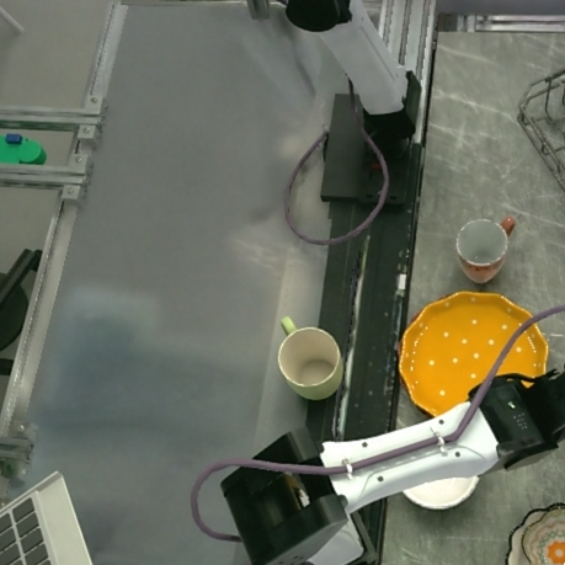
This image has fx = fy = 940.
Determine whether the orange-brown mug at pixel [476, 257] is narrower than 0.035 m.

nope

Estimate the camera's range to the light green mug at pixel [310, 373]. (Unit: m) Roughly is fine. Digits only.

1.3

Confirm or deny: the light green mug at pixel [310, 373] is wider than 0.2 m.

nope

